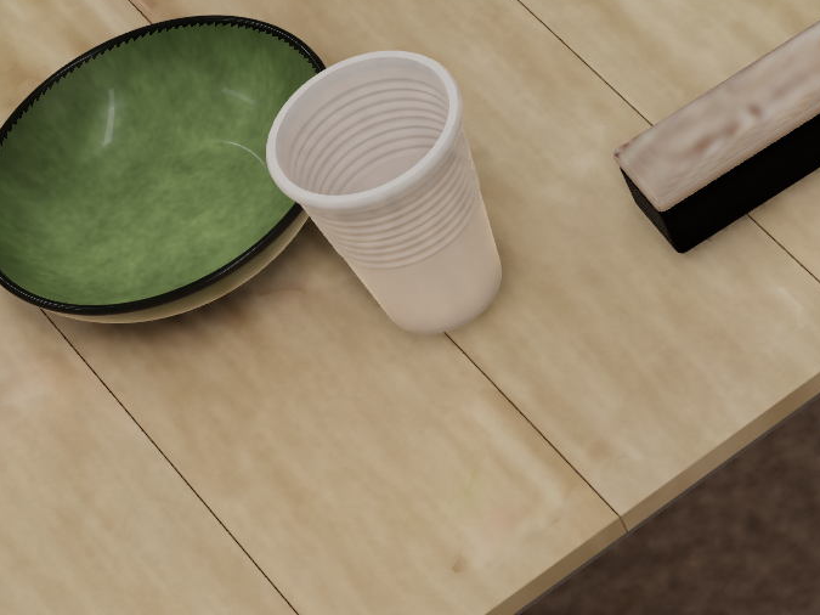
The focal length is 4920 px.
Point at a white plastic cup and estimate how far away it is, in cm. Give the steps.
Location: (410, 174)
Edges: (317, 75), (499, 287)
Apparent size = sqrt((499 - 317)**2 + (287 - 75)**2) = 279 px
Real size ~ 14.3 cm
Distance = focal length * real size / apparent size = 4920 * 14.3 / 279 = 252.2 cm
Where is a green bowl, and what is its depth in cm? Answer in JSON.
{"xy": [146, 193], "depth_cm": 261.6}
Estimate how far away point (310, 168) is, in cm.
246.2
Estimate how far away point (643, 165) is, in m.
2.454
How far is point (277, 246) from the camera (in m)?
2.509
